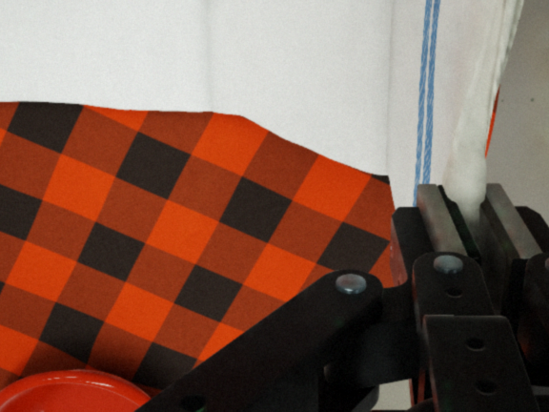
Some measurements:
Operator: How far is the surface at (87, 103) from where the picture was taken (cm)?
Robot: approx. 47.0cm
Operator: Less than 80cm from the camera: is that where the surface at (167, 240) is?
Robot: yes
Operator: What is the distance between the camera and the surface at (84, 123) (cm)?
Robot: approx. 48.0cm
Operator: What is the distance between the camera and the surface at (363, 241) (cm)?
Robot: approx. 50.9cm
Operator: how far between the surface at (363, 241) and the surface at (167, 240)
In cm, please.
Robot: approx. 14.8cm
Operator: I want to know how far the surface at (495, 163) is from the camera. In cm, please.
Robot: approx. 127.1cm
